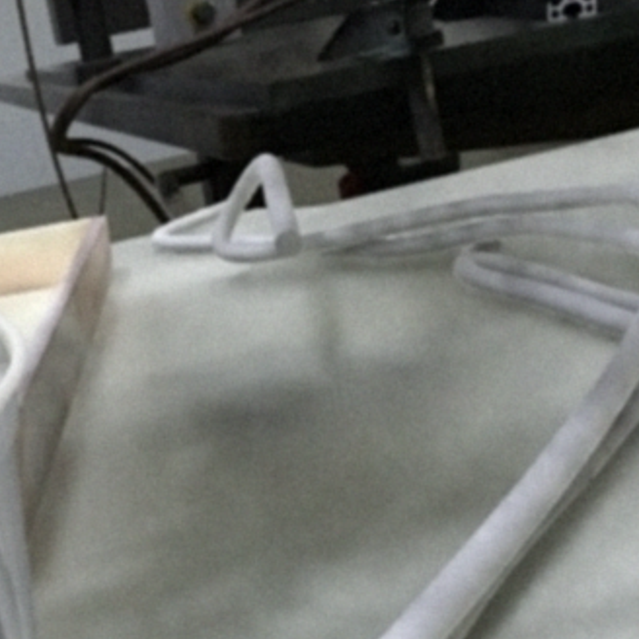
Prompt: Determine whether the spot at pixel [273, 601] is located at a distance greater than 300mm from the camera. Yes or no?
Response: no

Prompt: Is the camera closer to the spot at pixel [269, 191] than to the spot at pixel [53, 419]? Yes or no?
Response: no

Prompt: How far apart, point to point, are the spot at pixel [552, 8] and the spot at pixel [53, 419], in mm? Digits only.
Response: 533

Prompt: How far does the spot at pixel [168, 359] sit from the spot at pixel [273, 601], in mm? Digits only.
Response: 168

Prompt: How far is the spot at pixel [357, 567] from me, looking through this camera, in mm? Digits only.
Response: 217

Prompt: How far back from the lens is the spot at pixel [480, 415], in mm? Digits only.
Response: 283

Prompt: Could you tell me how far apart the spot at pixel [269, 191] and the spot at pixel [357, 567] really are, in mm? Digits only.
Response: 158

